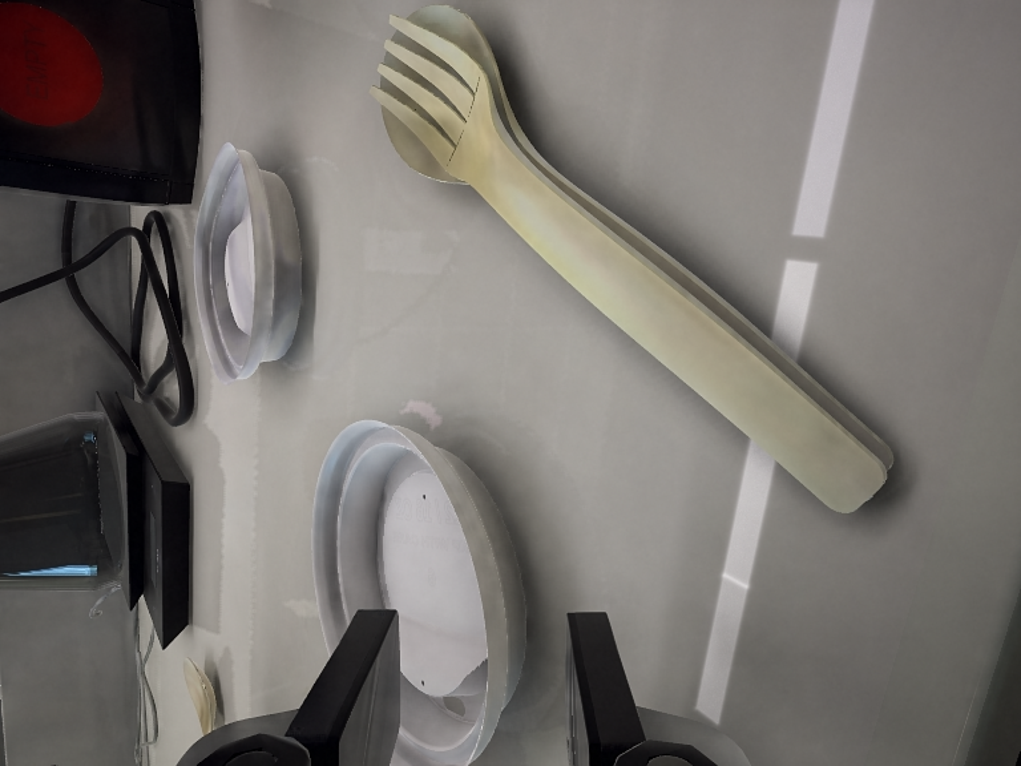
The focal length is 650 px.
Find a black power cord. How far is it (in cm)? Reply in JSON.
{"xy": [172, 303], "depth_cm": 39.0}
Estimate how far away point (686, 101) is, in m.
0.111
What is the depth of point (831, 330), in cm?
9.4
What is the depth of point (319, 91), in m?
0.226
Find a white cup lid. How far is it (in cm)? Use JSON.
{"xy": [233, 278], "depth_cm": 28.5}
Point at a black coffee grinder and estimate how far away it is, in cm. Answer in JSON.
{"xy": [188, 125], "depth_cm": 33.8}
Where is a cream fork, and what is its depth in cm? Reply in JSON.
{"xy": [739, 379], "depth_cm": 9.8}
